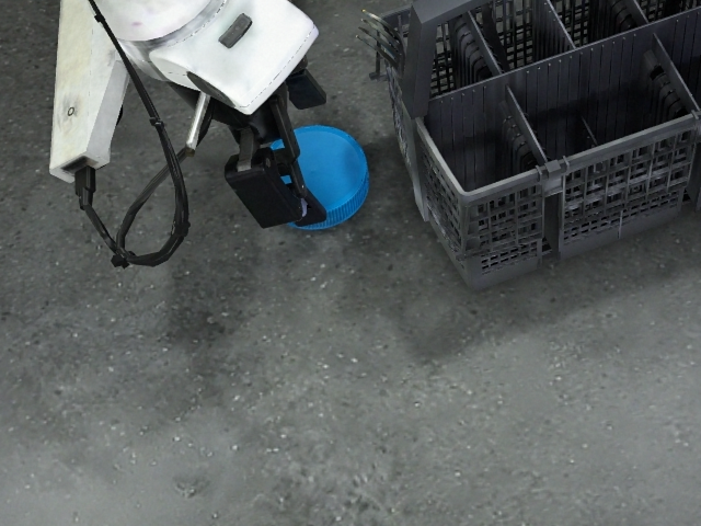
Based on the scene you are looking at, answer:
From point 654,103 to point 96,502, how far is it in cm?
42.9

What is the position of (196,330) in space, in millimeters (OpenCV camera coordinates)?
(-99, 44, 1161)

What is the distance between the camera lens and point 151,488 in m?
1.11

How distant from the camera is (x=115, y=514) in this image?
109.9 cm

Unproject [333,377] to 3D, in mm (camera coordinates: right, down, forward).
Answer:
(-11, 72, 1135)

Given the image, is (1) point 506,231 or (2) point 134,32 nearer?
(2) point 134,32

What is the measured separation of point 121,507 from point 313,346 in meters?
0.16

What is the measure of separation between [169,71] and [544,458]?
0.33 metres

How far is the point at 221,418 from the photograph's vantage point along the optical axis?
1.13 m

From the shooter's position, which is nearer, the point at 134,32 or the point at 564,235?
the point at 134,32

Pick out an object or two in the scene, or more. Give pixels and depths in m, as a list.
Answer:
- grey cutlery basket [657, 67]: 1.123 m
- fork [401, 58]: 1.076 m

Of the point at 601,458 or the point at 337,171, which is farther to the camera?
the point at 337,171

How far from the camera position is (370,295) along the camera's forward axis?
116.4 cm

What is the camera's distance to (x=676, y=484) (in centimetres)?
108.1

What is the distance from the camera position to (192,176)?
4.012 feet

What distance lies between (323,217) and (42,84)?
0.25 meters

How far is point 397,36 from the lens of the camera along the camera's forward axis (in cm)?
107.1

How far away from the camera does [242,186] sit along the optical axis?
1089 millimetres
